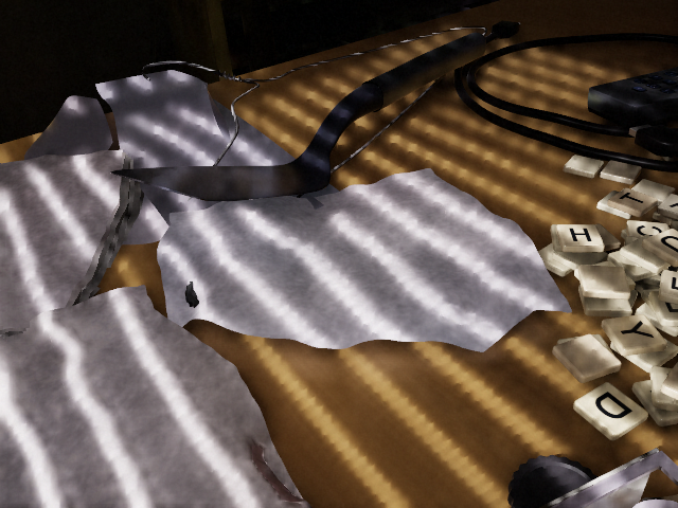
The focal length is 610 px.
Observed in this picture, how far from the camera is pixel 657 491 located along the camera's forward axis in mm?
200

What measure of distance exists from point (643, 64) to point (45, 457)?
0.52m

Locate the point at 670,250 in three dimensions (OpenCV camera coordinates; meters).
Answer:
(0.140, -0.002, 0.260)

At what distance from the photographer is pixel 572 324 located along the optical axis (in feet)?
0.87

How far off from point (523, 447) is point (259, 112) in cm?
34.3

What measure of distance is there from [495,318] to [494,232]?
55 millimetres

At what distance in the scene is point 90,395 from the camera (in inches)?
9.35

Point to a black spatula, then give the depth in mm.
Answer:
(216, 188), 307 mm

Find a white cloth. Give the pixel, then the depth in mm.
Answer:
[271,256], 304 mm

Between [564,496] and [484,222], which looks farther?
[484,222]

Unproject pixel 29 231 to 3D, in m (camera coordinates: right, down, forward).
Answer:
(-0.171, -0.013, 0.338)

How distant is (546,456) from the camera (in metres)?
0.21

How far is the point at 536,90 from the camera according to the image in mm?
480

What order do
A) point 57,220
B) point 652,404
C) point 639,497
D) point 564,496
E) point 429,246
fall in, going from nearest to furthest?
point 564,496 → point 639,497 → point 652,404 → point 429,246 → point 57,220

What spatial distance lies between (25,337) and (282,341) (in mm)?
113

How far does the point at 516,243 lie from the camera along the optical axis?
293 millimetres

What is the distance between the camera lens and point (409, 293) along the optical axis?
10.62 inches

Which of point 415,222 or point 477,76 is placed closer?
point 415,222

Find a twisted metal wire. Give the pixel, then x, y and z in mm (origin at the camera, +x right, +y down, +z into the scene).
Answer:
(250, 79), at (-74, -146, 513)

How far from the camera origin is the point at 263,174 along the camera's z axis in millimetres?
367
